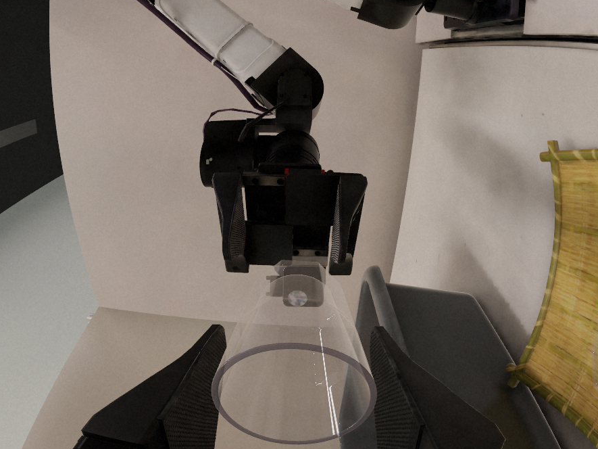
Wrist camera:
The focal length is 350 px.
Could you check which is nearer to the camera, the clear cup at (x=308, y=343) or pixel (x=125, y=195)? The clear cup at (x=308, y=343).
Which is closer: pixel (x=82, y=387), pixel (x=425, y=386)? Looks like pixel (x=425, y=386).
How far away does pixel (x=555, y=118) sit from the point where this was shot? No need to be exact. 26 centimetres or so.
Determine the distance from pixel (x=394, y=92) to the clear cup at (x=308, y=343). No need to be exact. Looks like 69 centimetres.
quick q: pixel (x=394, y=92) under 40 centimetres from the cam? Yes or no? No.
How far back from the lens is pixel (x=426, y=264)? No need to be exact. It's 61 centimetres away.
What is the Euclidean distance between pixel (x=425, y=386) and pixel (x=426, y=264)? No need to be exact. About 55 centimetres apart.
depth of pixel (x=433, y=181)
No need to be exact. I'd say 59 centimetres.
